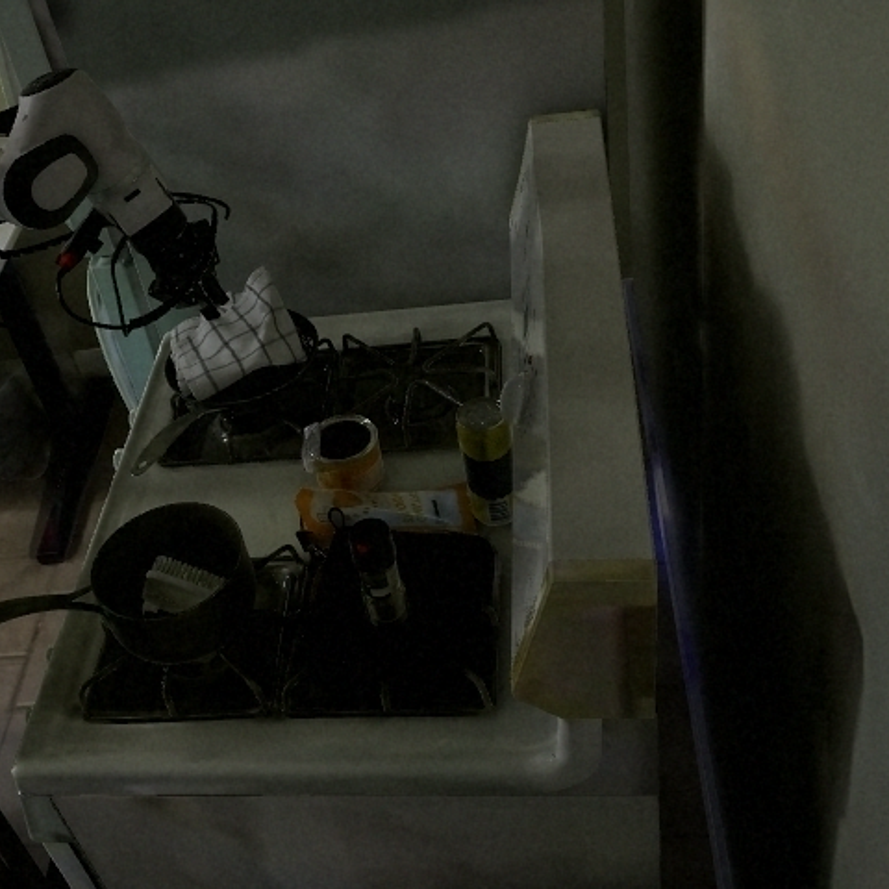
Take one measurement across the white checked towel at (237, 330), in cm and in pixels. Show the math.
Actual span ≈ 16.7 cm
Endpoints: (170, 356), (287, 311)
Span in pixels = √((287 - 170)² + (356 - 311)²) = 125 px
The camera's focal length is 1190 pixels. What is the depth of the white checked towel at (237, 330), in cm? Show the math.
Distance = focal length × actual span / span in pixels = 1190 × 16.7 / 125 = 159.0 cm
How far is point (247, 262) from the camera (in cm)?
169.4
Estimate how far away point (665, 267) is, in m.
2.127
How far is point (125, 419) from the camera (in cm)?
316.3
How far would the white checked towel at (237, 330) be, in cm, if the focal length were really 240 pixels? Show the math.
Distance = focal length × actual span / span in pixels = 240 × 16.7 / 125 = 32.1 cm
